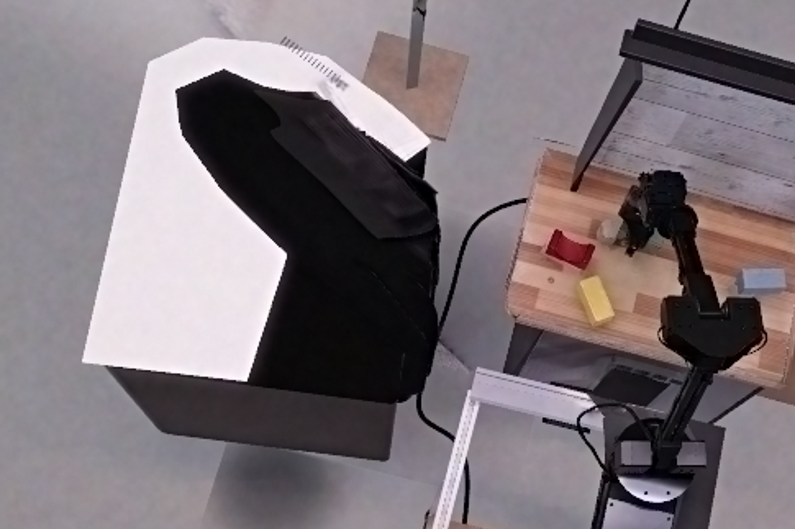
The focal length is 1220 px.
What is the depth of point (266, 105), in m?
1.715
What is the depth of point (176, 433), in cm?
204.5
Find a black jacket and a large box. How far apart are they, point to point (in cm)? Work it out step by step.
Black jacket: at (241, 140), depth ≈ 169.1 cm
Large box: at (256, 343), depth ≈ 163.8 cm
Gap in the image plane ≈ 28.1 cm
Depth gap = 169.1 - 163.8 = 5.3 cm
Straight-line distance = √(gap in the image plane² + depth gap²) = √(28.1² + 5.3²) = 28.6 cm
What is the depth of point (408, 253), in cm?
168.1
